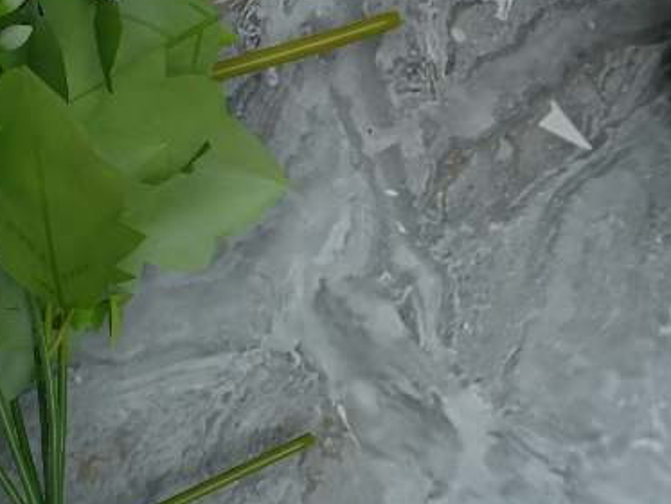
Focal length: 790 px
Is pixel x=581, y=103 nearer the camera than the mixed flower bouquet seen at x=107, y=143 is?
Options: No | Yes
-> No
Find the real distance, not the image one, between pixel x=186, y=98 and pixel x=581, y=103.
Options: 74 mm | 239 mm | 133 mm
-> 133 mm
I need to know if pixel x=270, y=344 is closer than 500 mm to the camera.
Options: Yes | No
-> Yes
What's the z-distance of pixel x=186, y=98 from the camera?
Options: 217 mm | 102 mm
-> 217 mm
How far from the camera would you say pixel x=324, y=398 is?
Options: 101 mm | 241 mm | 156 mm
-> 241 mm
